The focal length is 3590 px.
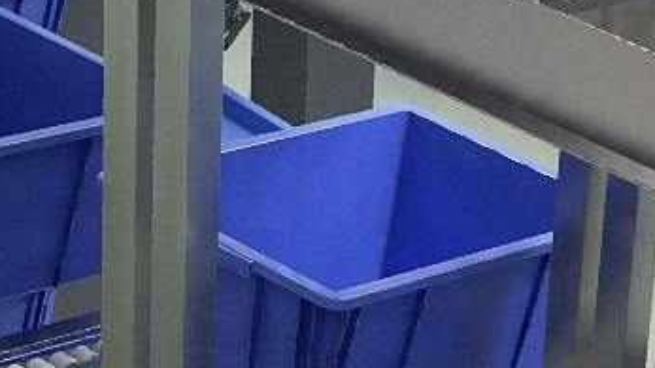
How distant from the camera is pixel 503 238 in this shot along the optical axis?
419.3 cm

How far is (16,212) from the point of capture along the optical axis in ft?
13.26

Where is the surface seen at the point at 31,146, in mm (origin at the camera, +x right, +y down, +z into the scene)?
(-329, -42, 3981)

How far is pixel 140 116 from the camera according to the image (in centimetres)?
322.5

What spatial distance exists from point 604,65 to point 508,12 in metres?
0.10

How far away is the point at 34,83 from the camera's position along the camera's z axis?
4316 millimetres

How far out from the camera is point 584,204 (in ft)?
12.55

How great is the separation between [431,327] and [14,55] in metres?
0.74

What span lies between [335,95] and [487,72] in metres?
2.86

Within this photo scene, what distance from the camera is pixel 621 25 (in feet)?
12.14

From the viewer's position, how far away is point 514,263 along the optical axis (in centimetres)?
394.7

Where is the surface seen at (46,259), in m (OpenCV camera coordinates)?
(-0.324, 0.087, 4.122)

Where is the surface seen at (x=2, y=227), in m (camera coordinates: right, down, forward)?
(-0.366, 0.049, 4.038)

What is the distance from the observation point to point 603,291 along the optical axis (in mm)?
3851

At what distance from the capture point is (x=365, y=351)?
12.495 ft
